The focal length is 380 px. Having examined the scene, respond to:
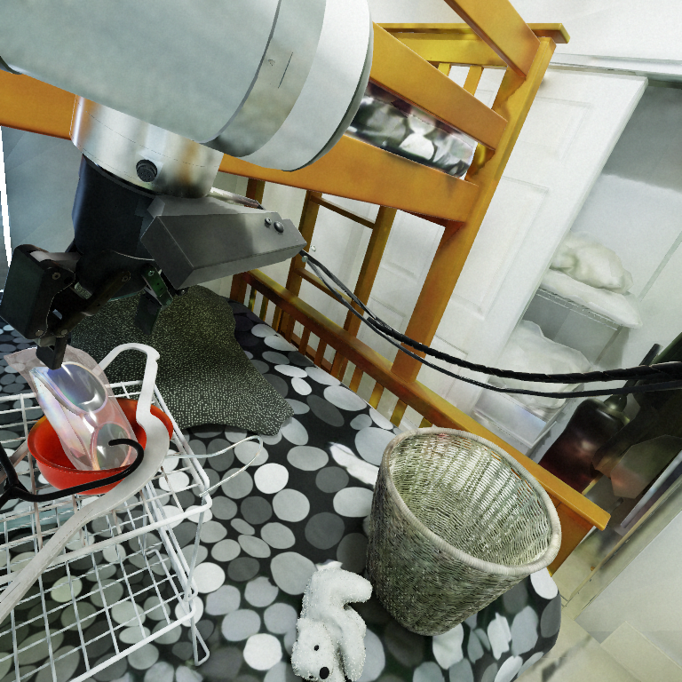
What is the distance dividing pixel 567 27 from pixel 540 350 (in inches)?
51.45

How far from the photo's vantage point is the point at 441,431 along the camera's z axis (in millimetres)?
730

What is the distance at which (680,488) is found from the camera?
4.408 ft

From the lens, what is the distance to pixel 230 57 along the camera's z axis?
132 millimetres

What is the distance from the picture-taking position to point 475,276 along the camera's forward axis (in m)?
1.803

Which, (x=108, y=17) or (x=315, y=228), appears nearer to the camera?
(x=108, y=17)

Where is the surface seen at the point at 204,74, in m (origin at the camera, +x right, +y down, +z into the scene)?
(-0.048, -0.094, 0.134)

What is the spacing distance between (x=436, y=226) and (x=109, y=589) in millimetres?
1848

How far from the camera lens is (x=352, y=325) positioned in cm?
139.5

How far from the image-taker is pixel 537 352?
187.7 centimetres

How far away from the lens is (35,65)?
0.122 m

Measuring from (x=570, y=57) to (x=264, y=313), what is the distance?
1.536 metres

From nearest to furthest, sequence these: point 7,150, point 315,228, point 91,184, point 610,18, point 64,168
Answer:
point 91,184 < point 7,150 < point 64,168 < point 610,18 < point 315,228

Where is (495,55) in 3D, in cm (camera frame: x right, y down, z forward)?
(35.7, -66.1, 88.0)

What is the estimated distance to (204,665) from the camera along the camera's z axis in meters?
0.562

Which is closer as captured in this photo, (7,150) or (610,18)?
(7,150)

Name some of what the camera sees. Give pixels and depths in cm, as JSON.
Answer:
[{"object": "woven basket", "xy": [436, 585], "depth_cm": 55.6}, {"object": "white wire rack", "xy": [189, 616], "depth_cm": 46.1}, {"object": "wire shelf", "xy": [207, 497], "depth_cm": 39.8}, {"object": "black hanger", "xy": [18, 488], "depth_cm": 31.4}, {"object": "white plastic hanger", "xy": [159, 434], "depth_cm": 38.4}]

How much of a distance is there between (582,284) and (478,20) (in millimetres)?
1447
